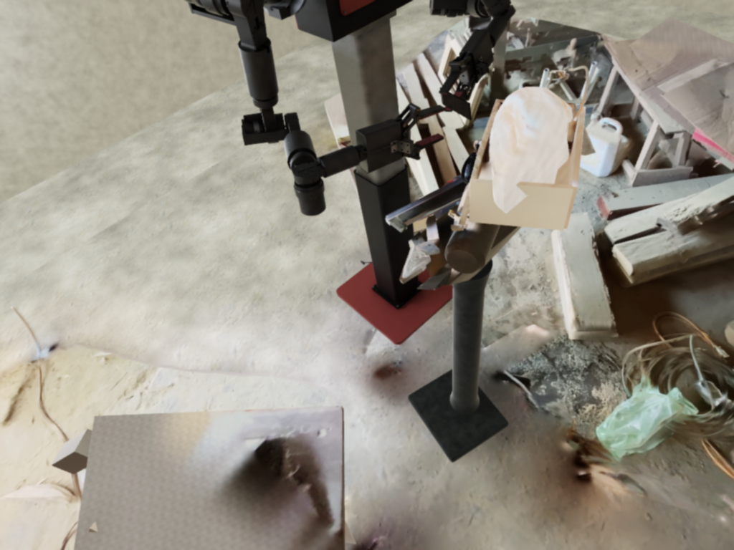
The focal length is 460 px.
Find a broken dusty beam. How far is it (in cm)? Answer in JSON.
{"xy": [644, 225], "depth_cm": 220.1}
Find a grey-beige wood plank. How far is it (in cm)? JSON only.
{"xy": [577, 258], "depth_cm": 213.2}
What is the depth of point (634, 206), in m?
2.39
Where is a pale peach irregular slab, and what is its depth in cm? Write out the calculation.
Pixel: (517, 138)
Opposite edges: (489, 141), (566, 160)
Apparent span = sqrt((566 - 489)**2 + (160 - 141)**2) = 79 px
Real span ~ 14.4 cm
Depth = focal length * real span / apparent span = 460 * 14.4 / 79 = 83.8 cm
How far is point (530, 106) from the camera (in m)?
0.85
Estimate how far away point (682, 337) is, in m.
1.83
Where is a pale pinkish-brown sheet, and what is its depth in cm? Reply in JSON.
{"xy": [699, 83], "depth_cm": 211.8}
